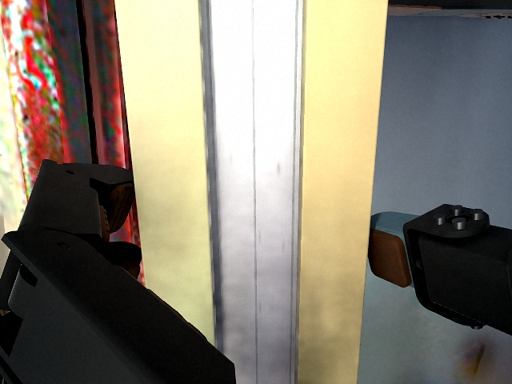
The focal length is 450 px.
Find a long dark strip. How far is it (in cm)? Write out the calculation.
Location: (74, 135)
Edges: (56, 83), (89, 80)
Span in the image = √((89 − 56)² + (83 − 80)²) = 33 px
Real span ≈ 1.2 cm
Depth = focal length × real span / span in the image = 450 × 1.2 / 33 = 16.4 cm
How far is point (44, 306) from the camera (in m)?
0.076
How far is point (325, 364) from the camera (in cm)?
16.9
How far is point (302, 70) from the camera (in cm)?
13.9
